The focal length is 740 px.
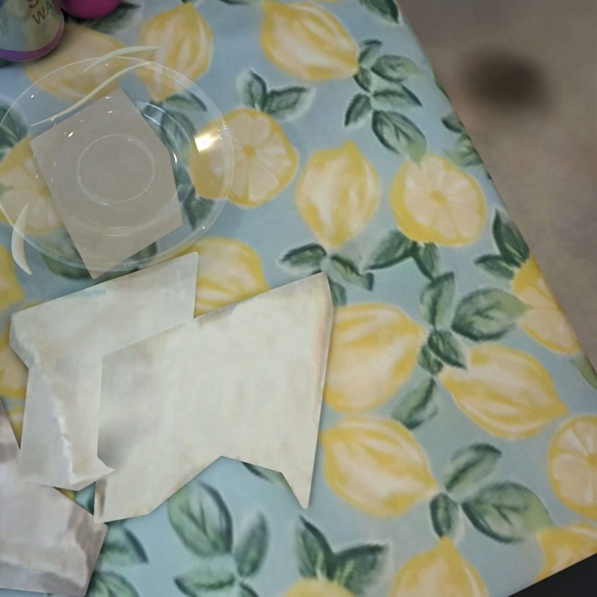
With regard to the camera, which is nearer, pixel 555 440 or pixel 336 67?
pixel 555 440

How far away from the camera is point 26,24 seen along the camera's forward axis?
52.9 centimetres

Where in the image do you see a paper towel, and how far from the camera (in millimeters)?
(223, 366), 515 millimeters

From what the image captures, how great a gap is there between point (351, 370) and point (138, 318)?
15.6 centimetres

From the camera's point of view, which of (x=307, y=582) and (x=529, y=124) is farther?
(x=529, y=124)

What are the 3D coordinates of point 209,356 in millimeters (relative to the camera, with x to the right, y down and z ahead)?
(-62, 40, 516)

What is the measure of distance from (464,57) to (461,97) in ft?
0.310

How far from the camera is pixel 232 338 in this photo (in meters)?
0.521

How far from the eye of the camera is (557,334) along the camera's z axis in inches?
21.67

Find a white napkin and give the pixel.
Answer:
[67,352]

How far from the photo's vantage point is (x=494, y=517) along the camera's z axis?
0.507m

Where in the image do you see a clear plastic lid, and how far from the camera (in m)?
(105, 187), 0.545 m

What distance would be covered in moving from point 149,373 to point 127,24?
286mm

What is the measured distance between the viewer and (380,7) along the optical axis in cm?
62.0

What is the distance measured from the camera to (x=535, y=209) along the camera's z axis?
1433 millimetres

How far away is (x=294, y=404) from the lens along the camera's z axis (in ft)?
1.682

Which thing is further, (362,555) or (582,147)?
(582,147)

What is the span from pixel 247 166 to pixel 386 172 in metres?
0.108

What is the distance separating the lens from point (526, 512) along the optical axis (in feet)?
1.673

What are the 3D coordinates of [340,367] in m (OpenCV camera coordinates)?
(0.030, 0.049, 0.527)
